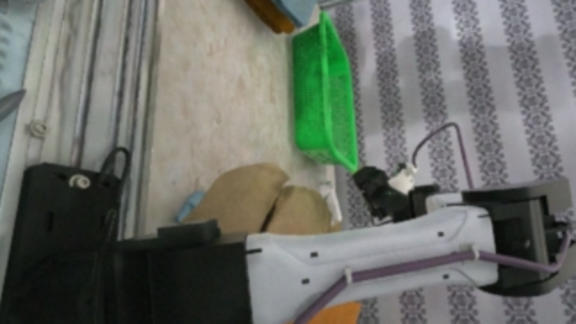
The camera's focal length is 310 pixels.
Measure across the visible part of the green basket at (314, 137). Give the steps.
True size ≈ 35.1 cm
Edge pixels: (316, 23), (327, 164)
Size in the image = sqrt((327 - 316)^2 + (164 - 23)^2) = 141 px
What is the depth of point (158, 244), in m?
0.20
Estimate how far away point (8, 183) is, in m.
0.22
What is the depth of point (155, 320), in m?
0.20
